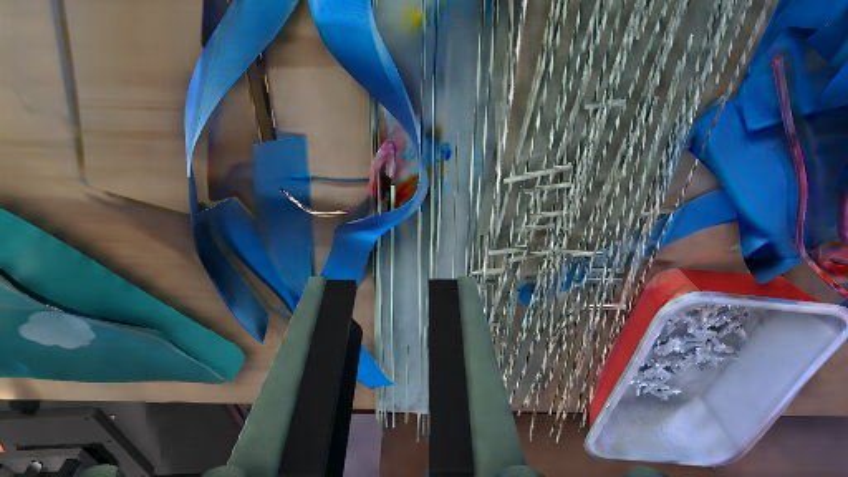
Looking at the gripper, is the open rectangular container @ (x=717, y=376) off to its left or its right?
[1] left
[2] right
[2] right
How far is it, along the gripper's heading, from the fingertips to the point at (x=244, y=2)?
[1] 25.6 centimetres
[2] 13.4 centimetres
[2] 13.4 centimetres
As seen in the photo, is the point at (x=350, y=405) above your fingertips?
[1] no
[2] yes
[1] no
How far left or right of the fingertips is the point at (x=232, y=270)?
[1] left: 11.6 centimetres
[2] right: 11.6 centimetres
[1] left: 11.6 centimetres
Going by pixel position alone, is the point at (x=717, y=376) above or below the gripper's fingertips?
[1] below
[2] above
[1] below
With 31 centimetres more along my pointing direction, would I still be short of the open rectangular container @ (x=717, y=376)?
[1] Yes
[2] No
[2] No
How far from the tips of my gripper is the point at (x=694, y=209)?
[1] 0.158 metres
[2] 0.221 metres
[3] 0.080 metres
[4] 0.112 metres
[2] 0.221 metres
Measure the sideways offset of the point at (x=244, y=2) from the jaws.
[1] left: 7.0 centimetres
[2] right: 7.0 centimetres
[1] left: 7.0 centimetres
